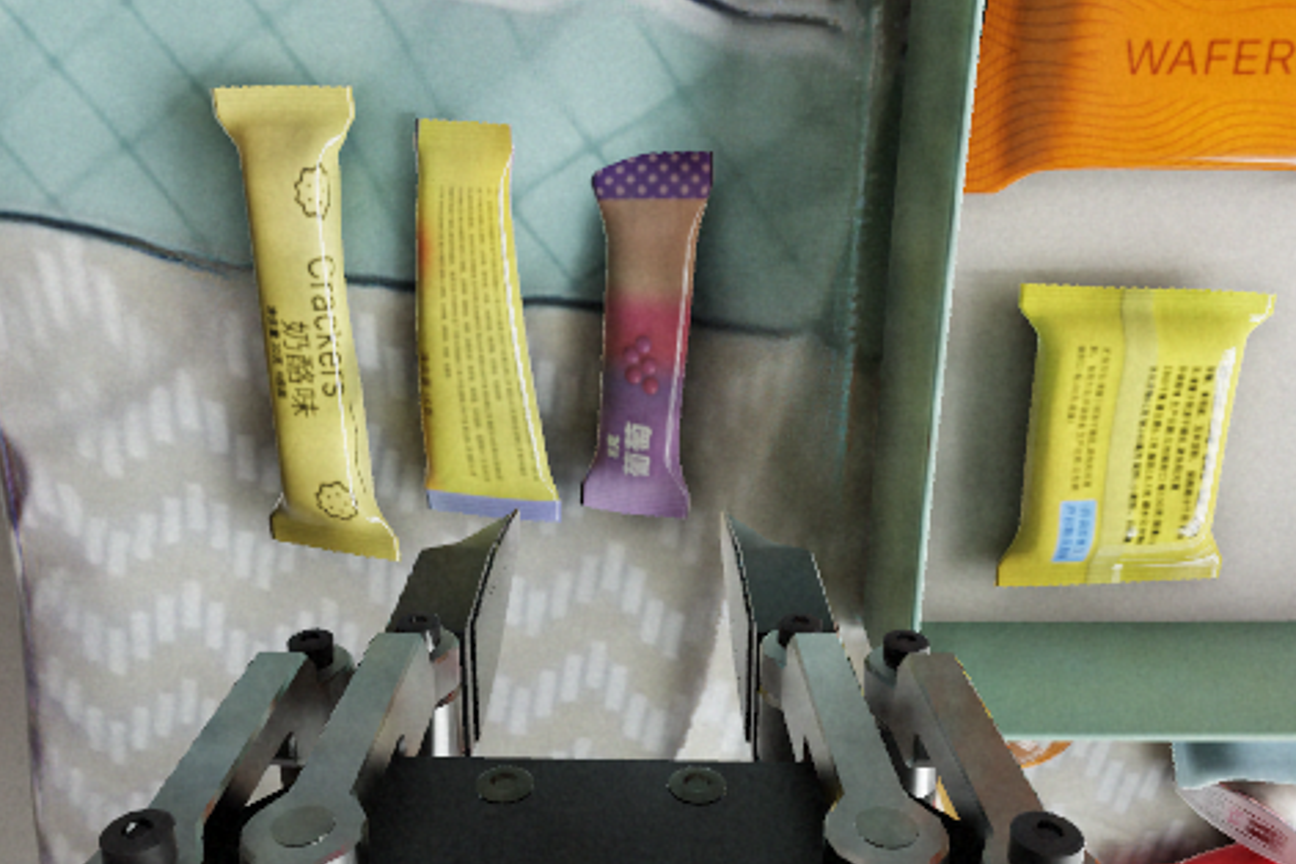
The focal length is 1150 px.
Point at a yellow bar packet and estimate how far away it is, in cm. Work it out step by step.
Pixel: (466, 372)
Edge pixels: (473, 121), (493, 516)
Size in the image = √((493 − 473)² + (516 − 121)²) = 396 px
True size ≈ 10.7 cm
Depth = focal length × true size ÷ size in the image = 1150 × 10.7 ÷ 396 = 31.1 cm
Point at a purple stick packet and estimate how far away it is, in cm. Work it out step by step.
Pixel: (639, 441)
Edge pixels: (641, 514), (651, 151)
Size in the image = √((651 − 641)² + (514 − 151)²) = 363 px
True size ≈ 9.7 cm
Depth = focal length × true size ÷ size in the image = 1150 × 9.7 ÷ 363 = 30.7 cm
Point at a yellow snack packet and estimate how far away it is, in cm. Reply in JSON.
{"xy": [1143, 460], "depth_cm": 29.1}
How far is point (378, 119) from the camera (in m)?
0.28
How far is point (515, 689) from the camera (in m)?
0.34
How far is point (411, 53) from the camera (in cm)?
27.7
